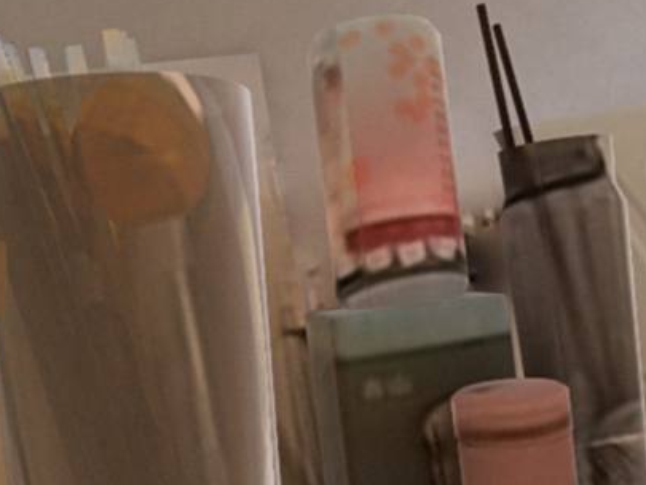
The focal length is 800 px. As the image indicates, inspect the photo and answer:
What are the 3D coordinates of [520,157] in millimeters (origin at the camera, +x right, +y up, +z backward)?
(92, 40, -370)

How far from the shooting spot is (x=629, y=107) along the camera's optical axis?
462 mm

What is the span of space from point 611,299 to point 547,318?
0.03 meters

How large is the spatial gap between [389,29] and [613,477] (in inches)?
8.81

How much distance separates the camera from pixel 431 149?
0.34 meters

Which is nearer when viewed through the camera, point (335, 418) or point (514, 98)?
point (335, 418)

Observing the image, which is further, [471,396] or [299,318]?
[299,318]

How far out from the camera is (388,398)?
33.4cm

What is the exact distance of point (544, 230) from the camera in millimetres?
361

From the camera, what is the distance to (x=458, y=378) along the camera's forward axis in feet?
1.12

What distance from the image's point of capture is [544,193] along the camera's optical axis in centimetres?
36.3

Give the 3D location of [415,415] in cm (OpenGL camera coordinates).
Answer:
(3.9, -7.4, -33.6)

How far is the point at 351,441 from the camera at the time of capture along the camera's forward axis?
0.33 m

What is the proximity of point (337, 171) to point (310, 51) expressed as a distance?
0.189ft

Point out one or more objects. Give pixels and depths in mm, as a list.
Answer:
- tall cylindrical stick holder (594, 273): 357 mm
- thin black stick (496, 74): 381 mm

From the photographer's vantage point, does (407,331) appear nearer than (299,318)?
Yes

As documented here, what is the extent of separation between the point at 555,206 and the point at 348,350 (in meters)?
0.12

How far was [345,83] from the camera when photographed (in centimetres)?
34.5
